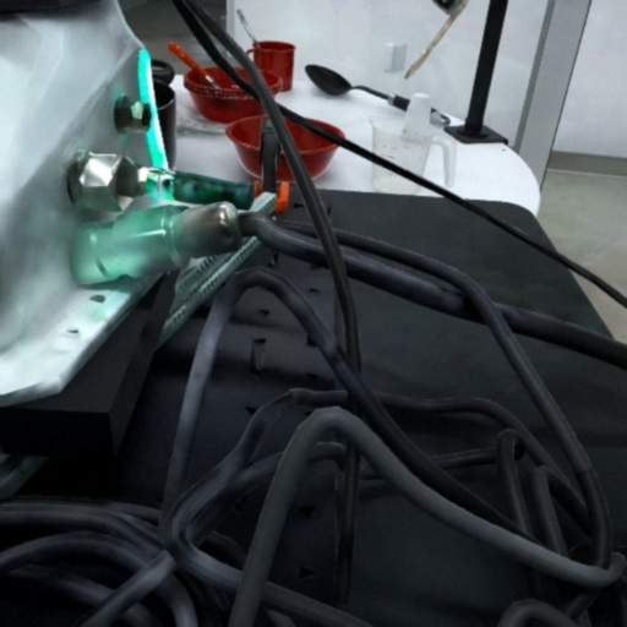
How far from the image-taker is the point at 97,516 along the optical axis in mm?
195

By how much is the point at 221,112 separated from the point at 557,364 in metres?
0.83

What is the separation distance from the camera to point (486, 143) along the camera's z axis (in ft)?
3.57

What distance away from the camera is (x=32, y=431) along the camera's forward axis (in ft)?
0.69

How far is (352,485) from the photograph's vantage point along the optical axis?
7.42 inches

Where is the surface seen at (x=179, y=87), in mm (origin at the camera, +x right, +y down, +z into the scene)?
(-261, -441, 1264)

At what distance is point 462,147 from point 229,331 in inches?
33.21

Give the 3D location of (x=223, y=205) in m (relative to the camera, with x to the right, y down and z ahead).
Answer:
(-0.033, -0.040, 0.239)

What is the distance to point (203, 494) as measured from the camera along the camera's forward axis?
177mm

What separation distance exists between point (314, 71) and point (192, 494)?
1.26 m

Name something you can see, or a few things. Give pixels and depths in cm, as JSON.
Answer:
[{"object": "black serving spoon", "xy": [333, 82], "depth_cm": 131.2}, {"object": "small wooden spoon", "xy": [414, 69], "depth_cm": 78.4}, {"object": "clear container", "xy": [416, 141], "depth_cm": 82.1}, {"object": "red-handled spoon", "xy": [181, 56], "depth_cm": 109.2}]

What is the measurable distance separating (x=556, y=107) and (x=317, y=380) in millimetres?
1289

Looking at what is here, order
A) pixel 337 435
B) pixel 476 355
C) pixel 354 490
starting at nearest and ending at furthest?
pixel 354 490 → pixel 337 435 → pixel 476 355

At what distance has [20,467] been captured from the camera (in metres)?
0.23

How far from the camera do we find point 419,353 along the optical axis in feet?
1.10

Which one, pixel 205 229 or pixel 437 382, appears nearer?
pixel 205 229

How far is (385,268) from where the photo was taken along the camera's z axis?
24.1 centimetres

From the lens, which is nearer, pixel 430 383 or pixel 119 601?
pixel 119 601
